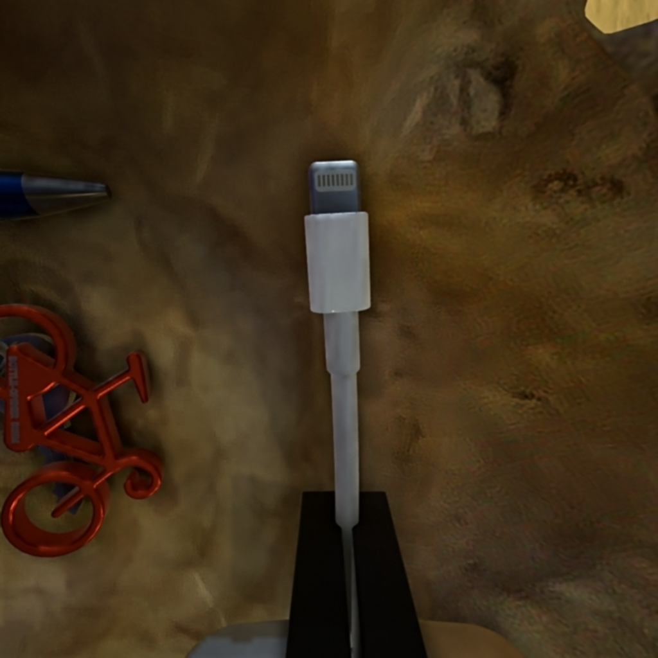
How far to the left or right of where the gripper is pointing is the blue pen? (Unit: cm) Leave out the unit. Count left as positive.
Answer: 6.1
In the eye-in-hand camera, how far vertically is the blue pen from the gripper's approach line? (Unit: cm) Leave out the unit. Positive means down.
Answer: -6.6
